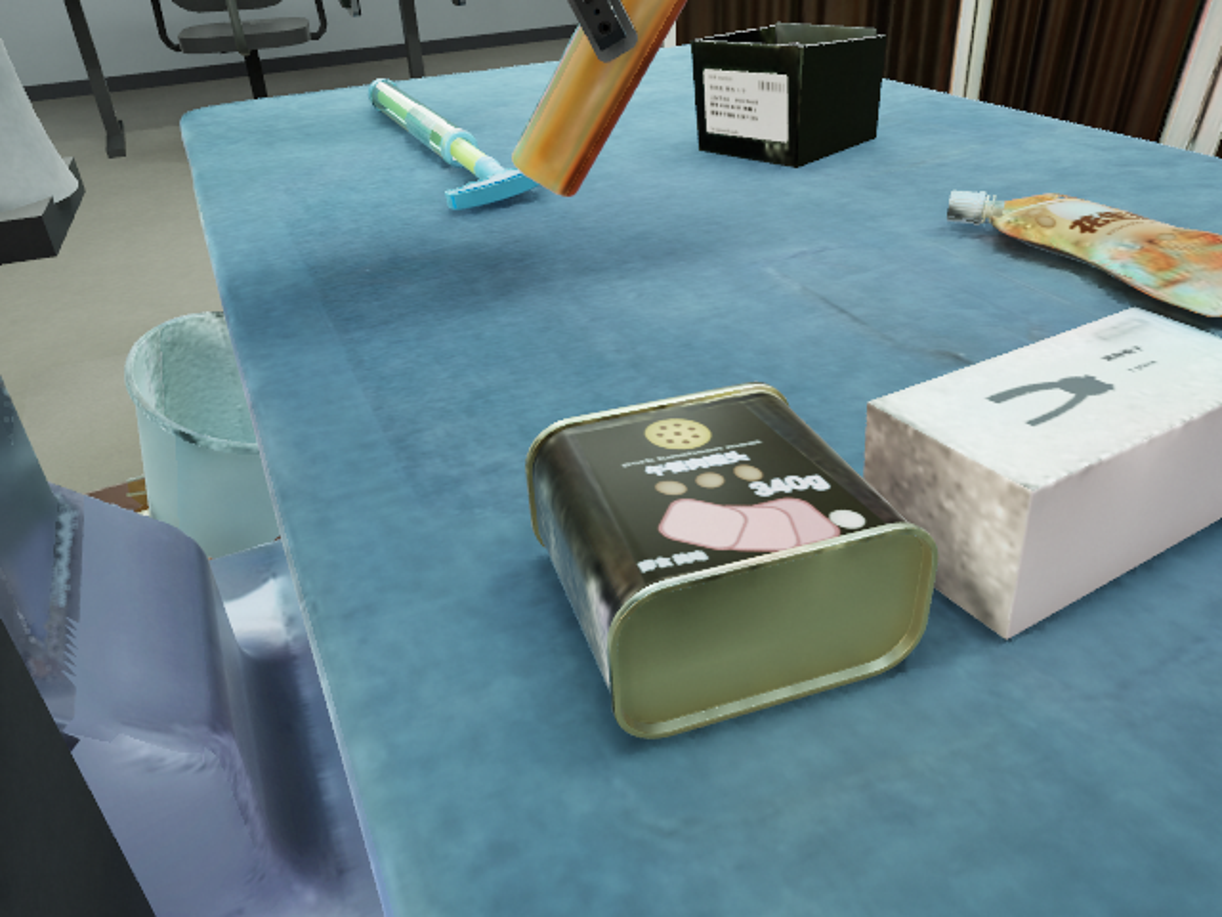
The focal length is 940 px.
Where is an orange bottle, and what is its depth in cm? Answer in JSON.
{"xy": [602, 88], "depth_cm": 47.8}
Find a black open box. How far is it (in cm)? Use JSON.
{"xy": [785, 107], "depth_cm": 69.9}
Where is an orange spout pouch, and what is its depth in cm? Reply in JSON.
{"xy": [1171, 279], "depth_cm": 46.9}
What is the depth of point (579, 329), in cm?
48.5
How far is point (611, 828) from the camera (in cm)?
23.2
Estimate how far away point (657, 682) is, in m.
0.248
